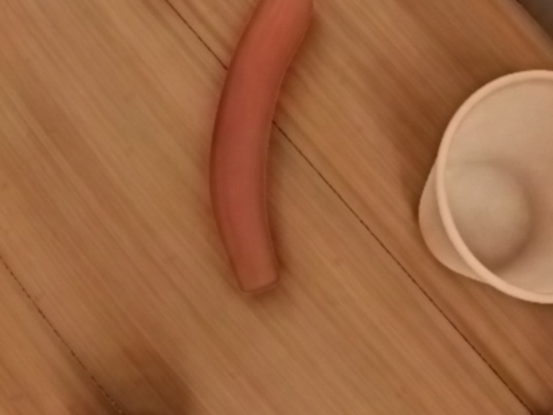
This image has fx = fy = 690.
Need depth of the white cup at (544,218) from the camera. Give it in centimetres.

32 centimeters.

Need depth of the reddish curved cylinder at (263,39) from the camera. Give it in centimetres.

31 centimeters.

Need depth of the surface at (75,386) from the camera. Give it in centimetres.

32 centimeters.

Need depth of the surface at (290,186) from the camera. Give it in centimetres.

33 centimeters.

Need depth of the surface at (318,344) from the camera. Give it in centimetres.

32 centimeters.

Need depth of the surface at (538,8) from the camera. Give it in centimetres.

66 centimeters.

